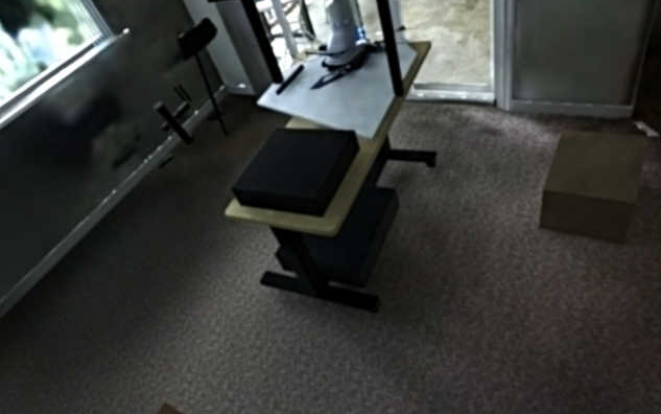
is the spot at pixel (603, 212) behind the spot at pixel (226, 182) depth-wise
Write 1 for yes and 0 for no. Answer: 0
Is the spot at pixel (240, 187) more distant from the camera than 10 feet? Write 1 for yes and 0 for no. Answer: 0
What distance separates the spot at pixel (146, 31) from the spot at pixel (467, 318) (feet)? No need to be exact. Answer: about 9 feet
Work out how far the spot at pixel (351, 165) is from the camera's viewpoint. Report lengths in feet. No need to be exact. Answer: about 5 feet
